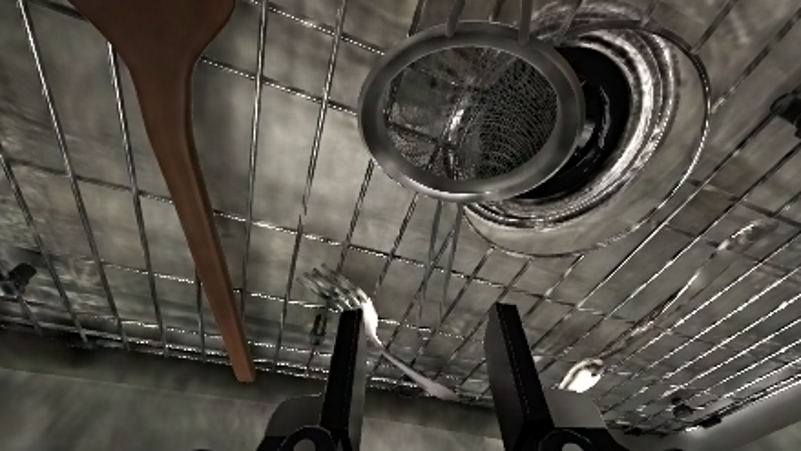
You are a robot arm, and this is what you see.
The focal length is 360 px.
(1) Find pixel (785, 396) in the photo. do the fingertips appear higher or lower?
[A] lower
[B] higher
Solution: B
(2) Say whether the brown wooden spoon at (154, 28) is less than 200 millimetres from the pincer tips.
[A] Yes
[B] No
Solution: A
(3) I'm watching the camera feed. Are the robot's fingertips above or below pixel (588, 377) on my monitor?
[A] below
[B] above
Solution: B
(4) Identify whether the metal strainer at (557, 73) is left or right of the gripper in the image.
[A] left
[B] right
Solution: B
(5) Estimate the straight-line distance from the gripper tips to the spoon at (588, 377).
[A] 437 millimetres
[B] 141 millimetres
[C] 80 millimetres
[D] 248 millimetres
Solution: D
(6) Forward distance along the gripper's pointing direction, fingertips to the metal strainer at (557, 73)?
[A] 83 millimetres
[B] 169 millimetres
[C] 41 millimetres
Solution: C
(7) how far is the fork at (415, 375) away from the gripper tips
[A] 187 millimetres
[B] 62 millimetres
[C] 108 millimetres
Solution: A
